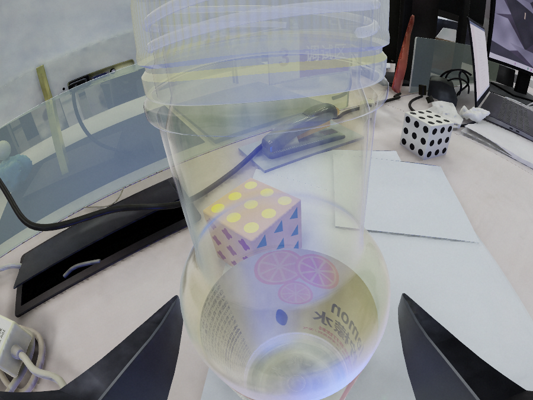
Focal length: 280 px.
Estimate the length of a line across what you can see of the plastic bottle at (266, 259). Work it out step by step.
Physical size ≈ 5.0 cm
Edges: (183, 267), (380, 250)
Size in pixels = √((380 − 183)² + (267 − 250)²) = 198 px
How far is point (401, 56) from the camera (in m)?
0.59
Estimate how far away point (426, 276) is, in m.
0.23
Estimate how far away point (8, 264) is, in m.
0.21
